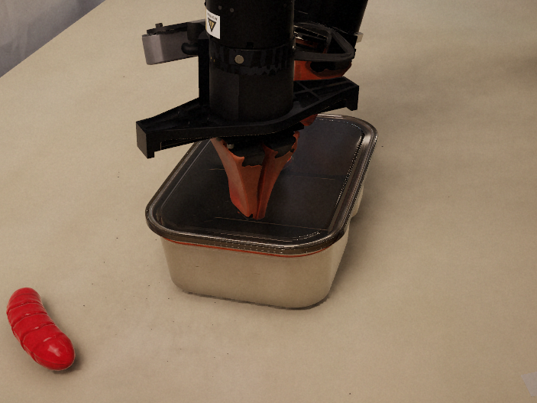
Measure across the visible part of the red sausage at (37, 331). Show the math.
True size ≈ 2.8 cm
Edge pixels: (20, 344), (53, 321)
Size in pixels = √((53 − 20)² + (344 − 321)²) = 40 px
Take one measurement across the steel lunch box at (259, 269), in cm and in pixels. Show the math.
True size ≈ 12.9 cm
Edge pixels: (170, 275), (339, 265)
Size in pixels = √((339 − 170)² + (275 − 265)²) = 169 px
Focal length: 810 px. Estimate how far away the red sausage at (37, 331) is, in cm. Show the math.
Depth = focal length × true size / size in pixels = 810 × 2.8 / 40 = 56.7 cm
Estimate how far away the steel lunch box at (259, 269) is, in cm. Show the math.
Depth = focal length × true size / size in pixels = 810 × 12.9 / 169 = 61.8 cm
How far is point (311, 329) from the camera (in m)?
0.582
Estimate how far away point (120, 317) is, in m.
0.619
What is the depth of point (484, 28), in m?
1.098
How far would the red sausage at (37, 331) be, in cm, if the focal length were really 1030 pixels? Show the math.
Depth = focal length × true size / size in pixels = 1030 × 2.8 / 40 = 72.1 cm
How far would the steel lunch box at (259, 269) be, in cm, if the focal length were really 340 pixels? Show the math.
Depth = focal length × true size / size in pixels = 340 × 12.9 / 169 = 26.0 cm
